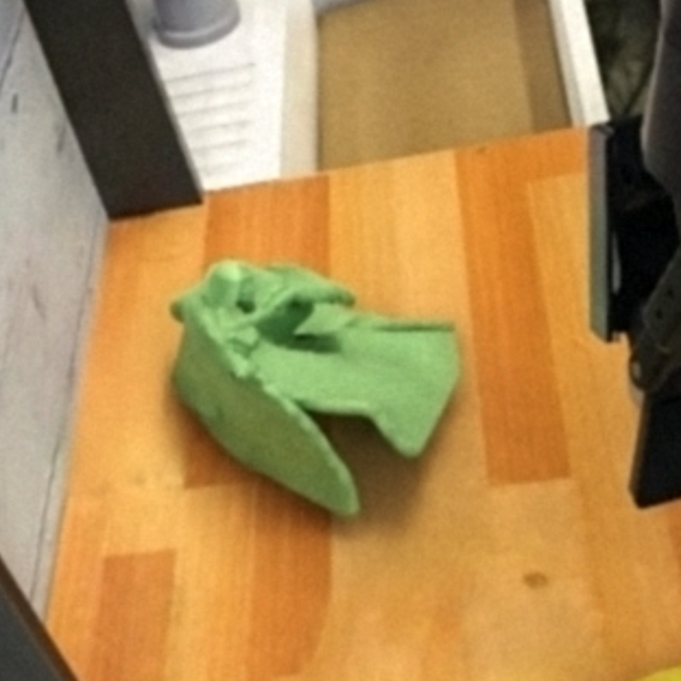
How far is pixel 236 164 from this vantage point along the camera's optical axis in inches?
29.73

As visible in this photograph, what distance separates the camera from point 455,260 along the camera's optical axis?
26.10 inches

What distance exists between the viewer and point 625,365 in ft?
1.948

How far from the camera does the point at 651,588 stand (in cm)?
51.0

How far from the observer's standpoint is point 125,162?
0.716 meters

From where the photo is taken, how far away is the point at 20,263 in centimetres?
60.2

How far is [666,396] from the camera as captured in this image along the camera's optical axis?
407mm

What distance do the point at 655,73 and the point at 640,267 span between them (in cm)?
9.4

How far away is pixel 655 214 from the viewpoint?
0.411m

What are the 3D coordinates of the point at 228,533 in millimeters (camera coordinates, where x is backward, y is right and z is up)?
(-565, -43, -74)

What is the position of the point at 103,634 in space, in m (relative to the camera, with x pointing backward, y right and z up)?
(-0.538, -0.087, -0.107)
